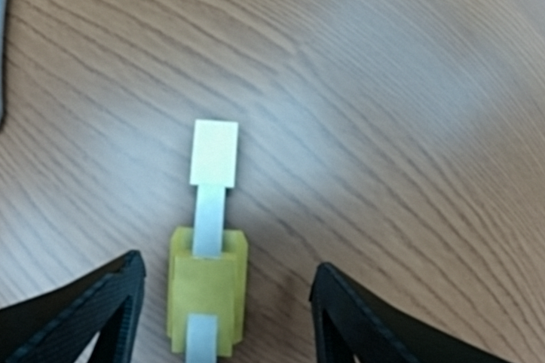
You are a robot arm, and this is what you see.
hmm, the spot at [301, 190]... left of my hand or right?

right

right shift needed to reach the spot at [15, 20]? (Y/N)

N

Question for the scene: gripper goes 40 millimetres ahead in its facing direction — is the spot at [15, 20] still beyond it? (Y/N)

Y

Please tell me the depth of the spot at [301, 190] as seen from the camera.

121 millimetres

